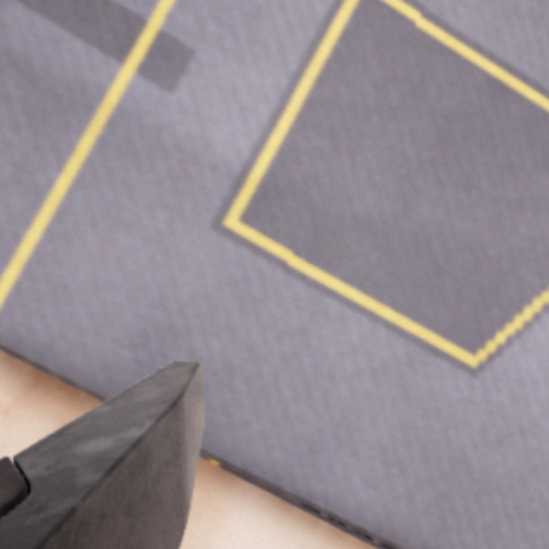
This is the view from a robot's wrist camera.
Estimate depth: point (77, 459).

approx. 3.1 in

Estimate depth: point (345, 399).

approx. 7.3 in

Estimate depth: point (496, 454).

approx. 7.4 in

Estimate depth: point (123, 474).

approx. 3.2 in

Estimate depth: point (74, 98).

approx. 7.0 in

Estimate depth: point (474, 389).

approx. 7.4 in

